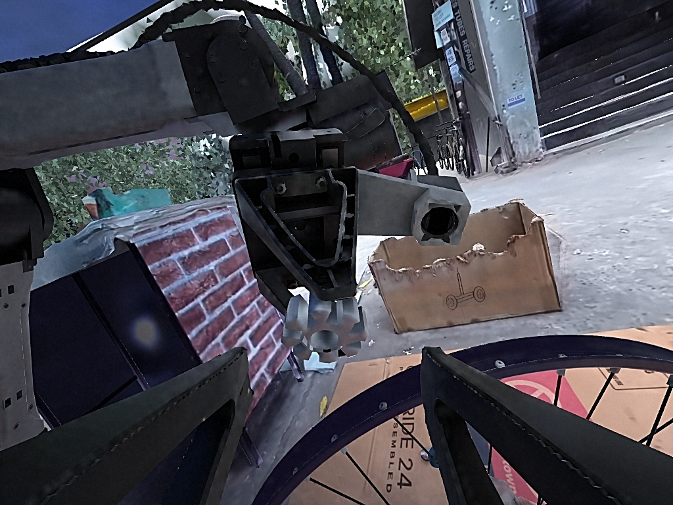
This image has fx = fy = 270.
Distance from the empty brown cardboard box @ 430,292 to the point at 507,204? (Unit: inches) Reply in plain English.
Somewhere around 21.2 in.

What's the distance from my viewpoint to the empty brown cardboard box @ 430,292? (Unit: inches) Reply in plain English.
The depth is 44.4 in.

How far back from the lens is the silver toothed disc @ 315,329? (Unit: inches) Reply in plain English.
Roughly 3.8 in.

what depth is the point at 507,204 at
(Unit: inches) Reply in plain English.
The camera is 47.9 in from the point at 507,204.

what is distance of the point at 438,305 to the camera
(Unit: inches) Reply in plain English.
About 44.6 in from the camera.

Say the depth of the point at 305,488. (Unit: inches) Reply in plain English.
Close to 27.5 in.

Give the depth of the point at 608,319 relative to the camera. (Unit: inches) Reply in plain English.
Roughly 34.4 in.

